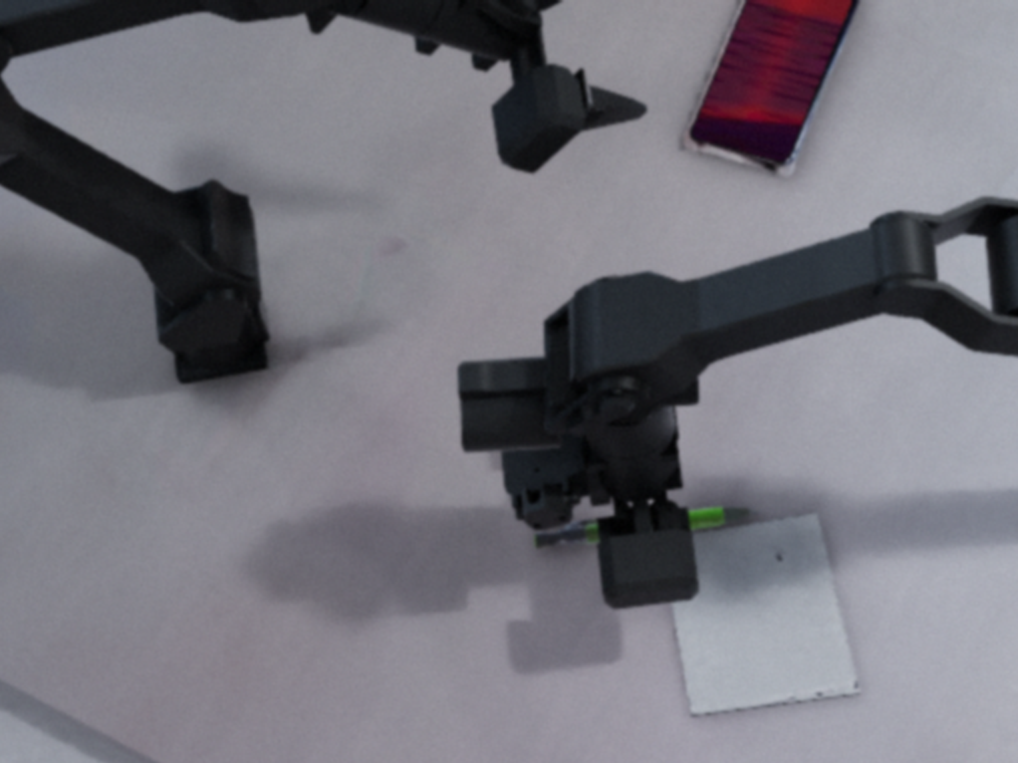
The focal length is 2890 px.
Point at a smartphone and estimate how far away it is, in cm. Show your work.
Pixel: (761, 87)
Edge pixels: (721, 53), (823, 94)
Size in the image = √((823 - 721)² + (94 - 53)²) = 110 px
Actual size ≈ 8.2 cm
Depth = focal length · actual size / size in the image = 2890 · 8.2 / 110 = 215.4 cm
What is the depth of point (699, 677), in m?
1.920
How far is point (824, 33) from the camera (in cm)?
209.6
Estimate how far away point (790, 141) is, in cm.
206.3
